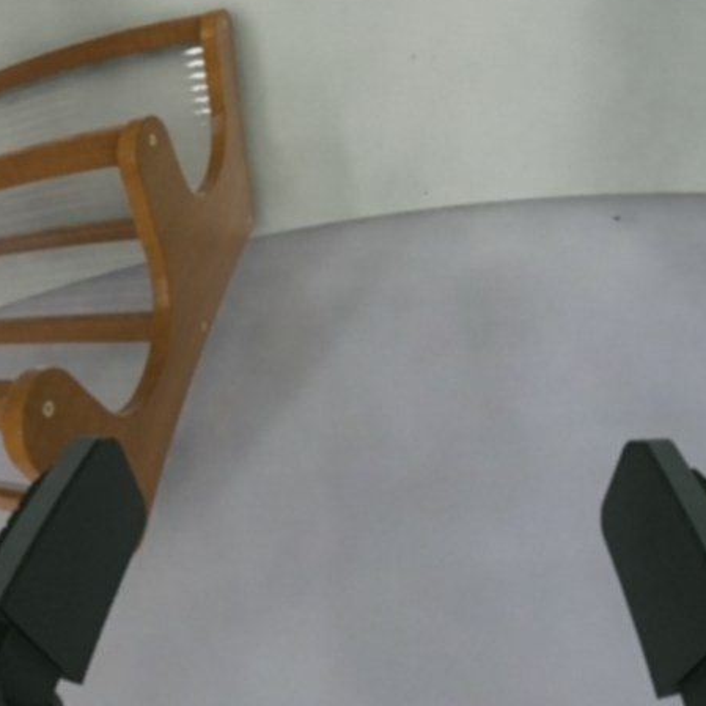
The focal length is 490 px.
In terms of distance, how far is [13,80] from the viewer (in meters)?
0.292

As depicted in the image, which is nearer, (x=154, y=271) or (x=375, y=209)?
(x=154, y=271)

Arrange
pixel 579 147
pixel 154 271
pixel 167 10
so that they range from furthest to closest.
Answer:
1. pixel 579 147
2. pixel 167 10
3. pixel 154 271

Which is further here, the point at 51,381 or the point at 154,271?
the point at 154,271

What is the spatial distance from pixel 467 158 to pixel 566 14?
0.143m

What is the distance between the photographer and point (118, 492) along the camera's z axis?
7.5 cm

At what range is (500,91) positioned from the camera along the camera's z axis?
321 millimetres

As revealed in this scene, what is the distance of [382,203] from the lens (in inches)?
15.80

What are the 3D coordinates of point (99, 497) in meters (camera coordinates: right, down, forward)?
(-0.041, 0.023, 0.069)

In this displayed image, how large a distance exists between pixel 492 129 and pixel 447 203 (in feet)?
0.252

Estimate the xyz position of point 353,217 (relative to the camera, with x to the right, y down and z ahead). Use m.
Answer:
(-0.001, -0.118, 0.413)

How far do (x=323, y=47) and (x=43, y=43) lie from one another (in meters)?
0.241

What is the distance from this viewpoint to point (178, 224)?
10.04 inches

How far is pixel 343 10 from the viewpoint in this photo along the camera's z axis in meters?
0.287

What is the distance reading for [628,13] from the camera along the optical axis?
0.256 meters

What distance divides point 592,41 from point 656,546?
0.367 meters

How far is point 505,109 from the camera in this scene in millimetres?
330
